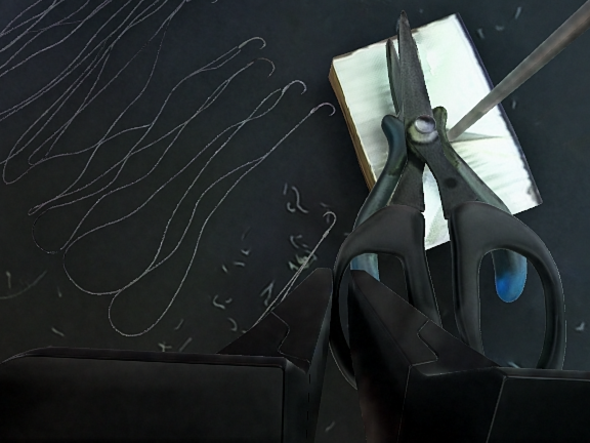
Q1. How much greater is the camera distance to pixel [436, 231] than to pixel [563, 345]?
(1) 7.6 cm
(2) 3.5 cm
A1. (1)

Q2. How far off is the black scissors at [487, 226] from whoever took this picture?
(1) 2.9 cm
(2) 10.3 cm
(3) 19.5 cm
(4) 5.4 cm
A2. (2)

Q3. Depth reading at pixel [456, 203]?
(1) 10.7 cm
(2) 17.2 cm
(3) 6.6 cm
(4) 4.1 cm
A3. (1)

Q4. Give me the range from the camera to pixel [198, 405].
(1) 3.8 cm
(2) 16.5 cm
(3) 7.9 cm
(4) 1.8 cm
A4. (1)

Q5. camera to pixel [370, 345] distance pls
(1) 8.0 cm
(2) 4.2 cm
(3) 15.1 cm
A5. (1)

